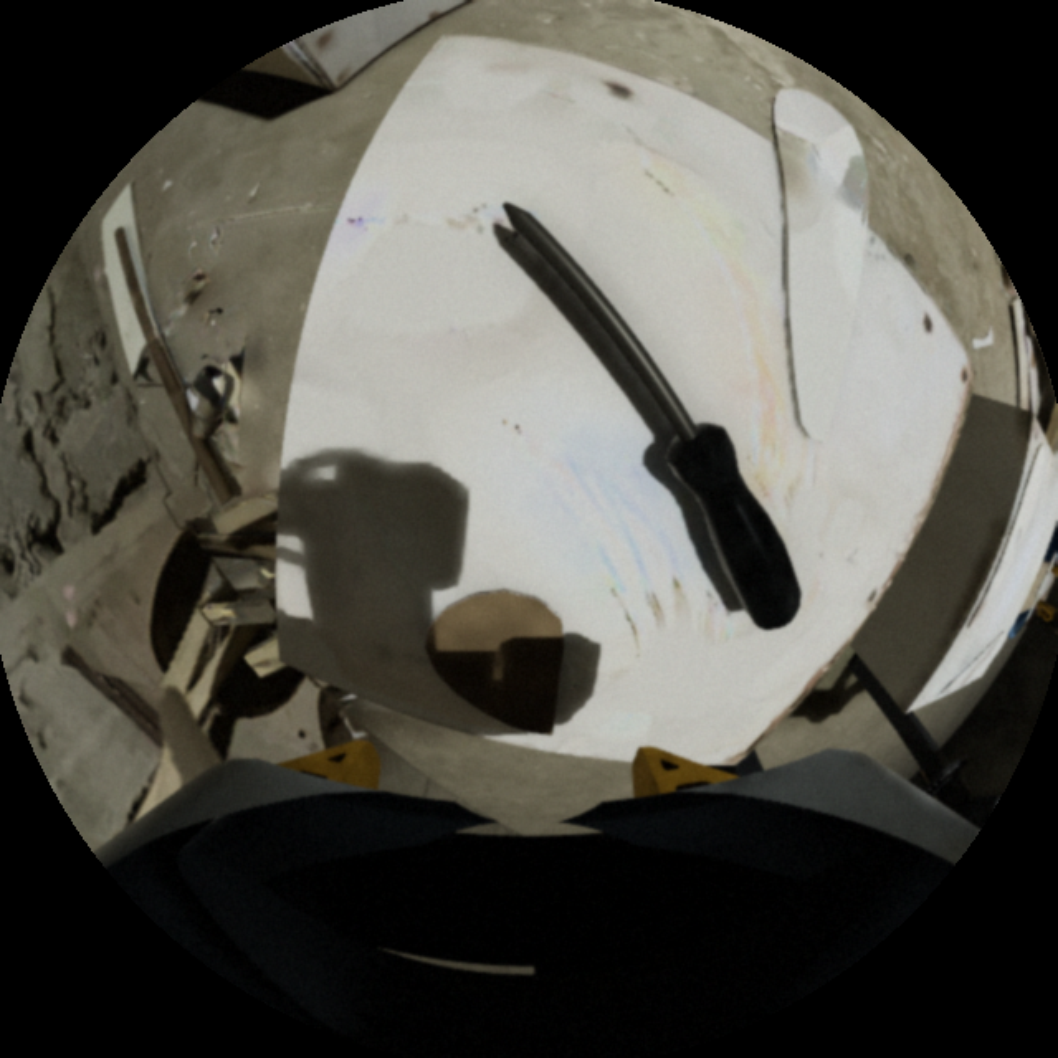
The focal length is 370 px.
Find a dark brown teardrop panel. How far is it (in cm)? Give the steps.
Location: (498, 632)
Edges: (424, 647), (562, 666)
Apparent size = √((562 − 424)² + (666 − 647)²) = 139 px
Physical size ≈ 5.8 cm
Distance = focal length × physical size ÷ apparent size = 370 × 5.8 ÷ 139 = 15.4 cm
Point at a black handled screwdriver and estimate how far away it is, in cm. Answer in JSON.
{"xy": [711, 481], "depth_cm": 9.9}
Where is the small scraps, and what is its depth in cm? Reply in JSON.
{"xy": [207, 407], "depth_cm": 35.5}
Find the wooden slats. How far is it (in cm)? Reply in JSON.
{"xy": [240, 514], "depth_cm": 37.9}
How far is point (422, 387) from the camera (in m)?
0.107
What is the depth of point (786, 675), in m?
0.165
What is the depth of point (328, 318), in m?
0.096
